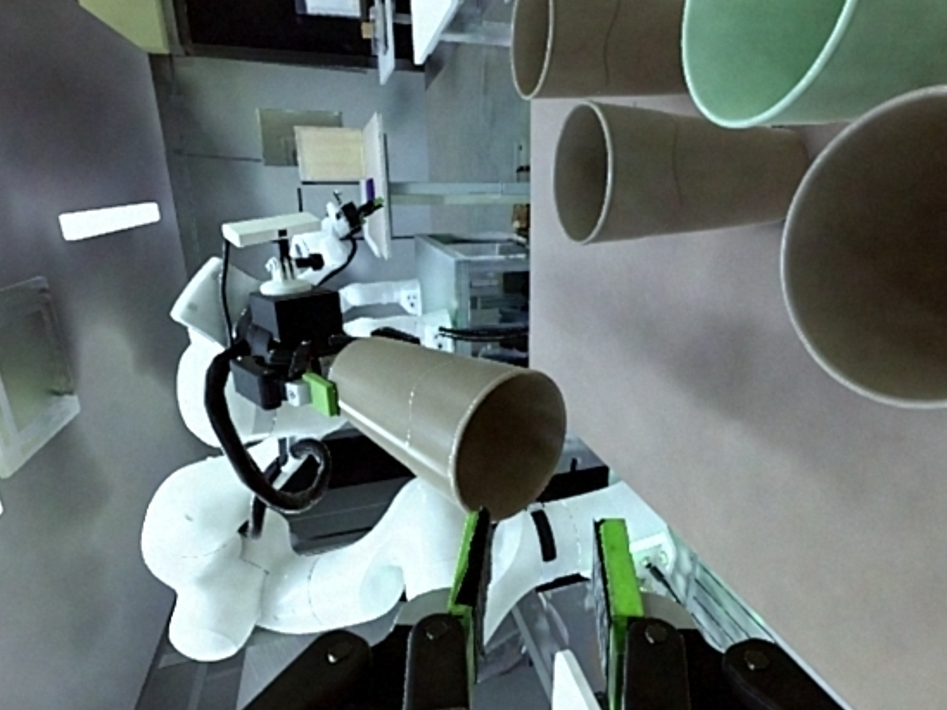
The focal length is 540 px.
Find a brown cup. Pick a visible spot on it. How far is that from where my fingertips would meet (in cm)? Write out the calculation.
Where the fingertips would meet: pixel (544, 547), depth ≈ 15.9 cm
Brown cup: pixel (911, 304), depth ≈ 20.5 cm
Forward = object depth - fingertip depth = 20.5 - 15.9 = 4.6 cm
Right of the fingertips ≈ 14.2 cm
Down from the fingertips ≈ -7.5 cm
Distance = sqrt(forward^2 + right^2 + down^2) = sqrt(4.6^2 + 14.2^2 + (-7.5)^2) = 16.7 cm
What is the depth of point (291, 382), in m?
0.383
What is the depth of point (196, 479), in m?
0.682
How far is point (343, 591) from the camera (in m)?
0.765
